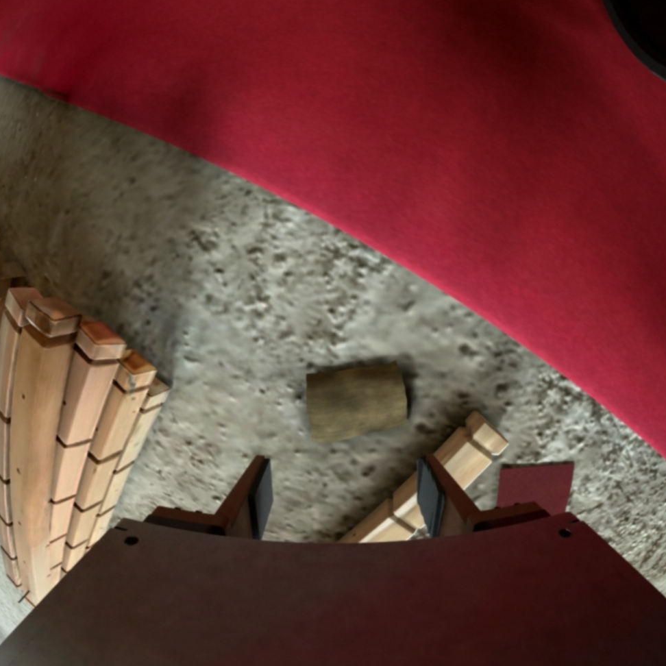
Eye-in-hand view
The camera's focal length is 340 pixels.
Question: Measure how far the wooden bar at pixel (x=39, y=368) and the pale wooden grooved rod at pixel (x=471, y=448) are from each other.
Answer: about 25.8cm

Question: What distance is the pale wooden grooved rod at pixel (x=471, y=448) from the camera at?
Answer: about 19.3cm

Question: Is it the case that the spot at (x=630, y=119) lies farther from the camera than the wooden bar at pixel (x=39, y=368)?
Answer: yes

Question: Depth reading at the spot at (x=329, y=420)?
Answer: about 22.1cm

Question: Now find how far the spot at (x=630, y=119) is from the spot at (x=656, y=537).
Answer: about 40.4cm

Question: depth from camera for the spot at (x=656, y=537)
Answer: about 19.8cm

